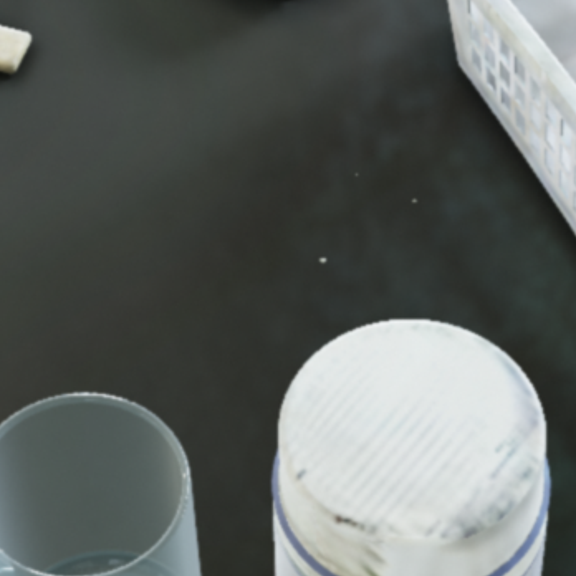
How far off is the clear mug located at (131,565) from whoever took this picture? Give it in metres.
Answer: 1.2 metres
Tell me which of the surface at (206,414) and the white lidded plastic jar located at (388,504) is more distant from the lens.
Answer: the surface at (206,414)
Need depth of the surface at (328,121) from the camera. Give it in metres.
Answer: 1.5 metres
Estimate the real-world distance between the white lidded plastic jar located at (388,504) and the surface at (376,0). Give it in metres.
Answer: 0.5 metres
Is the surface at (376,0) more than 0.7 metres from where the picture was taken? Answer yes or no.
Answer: yes
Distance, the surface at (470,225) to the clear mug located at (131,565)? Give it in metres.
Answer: 0.3 metres
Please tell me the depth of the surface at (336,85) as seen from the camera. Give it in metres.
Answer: 1.5 metres
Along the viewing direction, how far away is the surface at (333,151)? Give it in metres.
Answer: 1.5 metres
